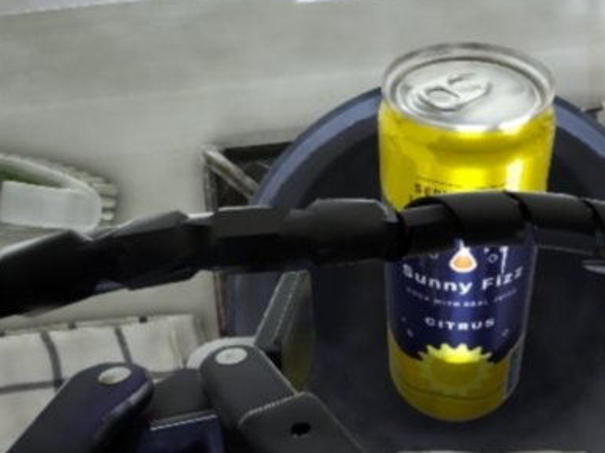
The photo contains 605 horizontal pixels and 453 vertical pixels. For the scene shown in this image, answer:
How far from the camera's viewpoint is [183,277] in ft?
0.359

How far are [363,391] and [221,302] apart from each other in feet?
0.310

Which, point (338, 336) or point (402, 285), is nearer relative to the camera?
point (402, 285)

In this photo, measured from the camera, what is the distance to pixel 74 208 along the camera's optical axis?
0.340 metres

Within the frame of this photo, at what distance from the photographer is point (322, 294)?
321mm

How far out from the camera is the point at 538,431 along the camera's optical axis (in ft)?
0.969

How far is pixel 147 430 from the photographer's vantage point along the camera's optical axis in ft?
0.387

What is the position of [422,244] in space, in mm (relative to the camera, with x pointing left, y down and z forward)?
(-19, 3, 106)

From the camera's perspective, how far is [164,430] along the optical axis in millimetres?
119

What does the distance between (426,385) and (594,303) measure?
101mm

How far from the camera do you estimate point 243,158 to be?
373mm

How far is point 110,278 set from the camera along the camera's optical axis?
0.107m

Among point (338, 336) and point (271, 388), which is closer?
point (271, 388)

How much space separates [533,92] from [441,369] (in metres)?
0.109

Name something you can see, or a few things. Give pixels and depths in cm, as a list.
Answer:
- grate (227, 171): 33.3 cm

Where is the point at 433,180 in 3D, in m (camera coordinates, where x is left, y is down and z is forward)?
(-0.039, -0.014, 0.195)

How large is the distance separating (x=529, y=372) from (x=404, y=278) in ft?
0.375

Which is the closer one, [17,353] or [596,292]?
[596,292]
